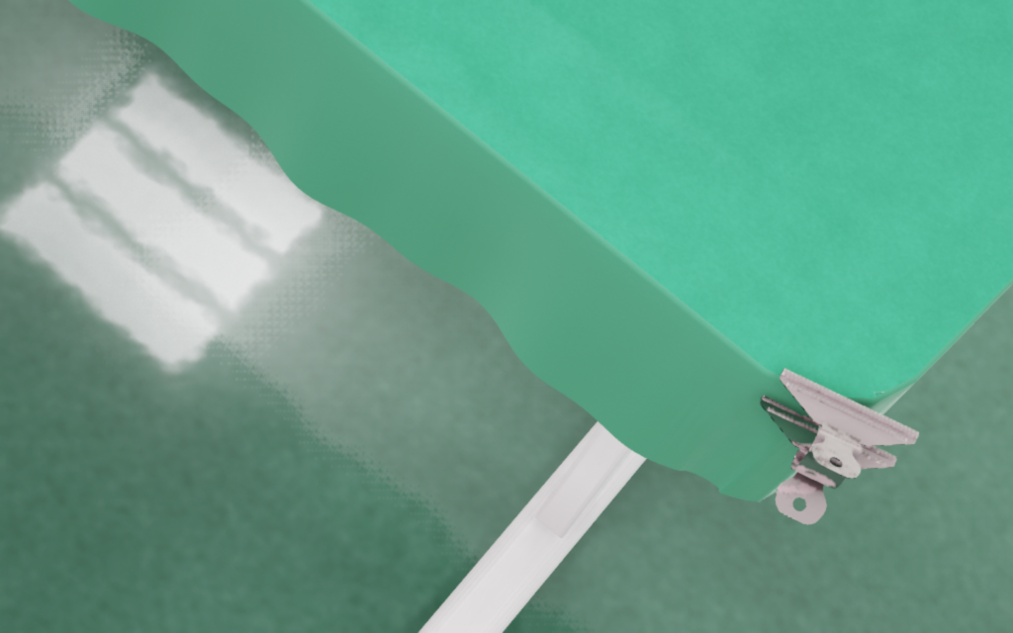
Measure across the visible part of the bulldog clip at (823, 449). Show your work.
Physical size ≈ 7.5 cm
Endpoints: (791, 518), (848, 398)
Size in pixels = √((848 - 791)² + (518 - 398)²) = 133 px
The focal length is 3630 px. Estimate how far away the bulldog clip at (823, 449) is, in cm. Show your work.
Distance from the camera = focal length · physical size / size in pixels = 3630 · 7.5 / 133 = 204.7 cm
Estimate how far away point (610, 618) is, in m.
2.782
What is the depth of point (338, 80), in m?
2.082
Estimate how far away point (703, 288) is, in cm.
204.1
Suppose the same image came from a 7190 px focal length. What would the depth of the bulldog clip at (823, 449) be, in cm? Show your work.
Distance from the camera = focal length · physical size / size in pixels = 7190 · 7.5 / 133 = 405.5 cm
